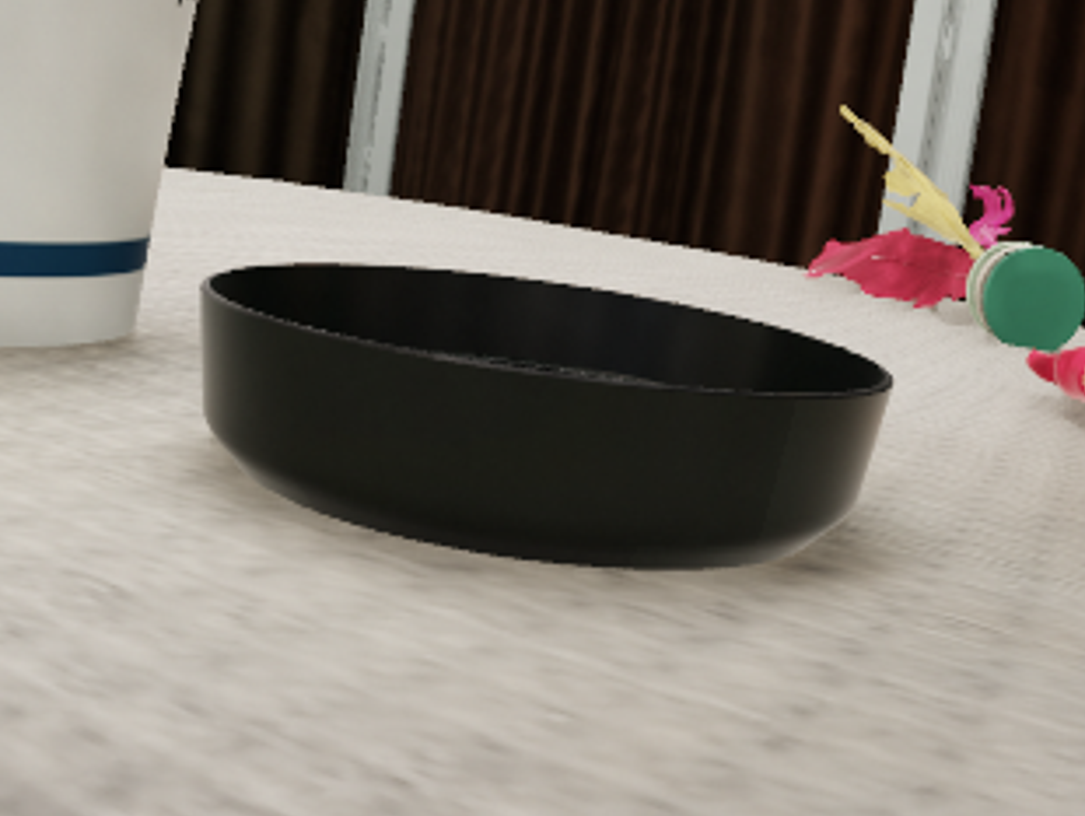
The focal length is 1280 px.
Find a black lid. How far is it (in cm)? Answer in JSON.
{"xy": [586, 457], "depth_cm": 11.4}
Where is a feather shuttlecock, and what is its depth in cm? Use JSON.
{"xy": [1030, 299], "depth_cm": 43.0}
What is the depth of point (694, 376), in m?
0.184
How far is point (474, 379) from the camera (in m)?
0.112
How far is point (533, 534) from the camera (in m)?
0.117
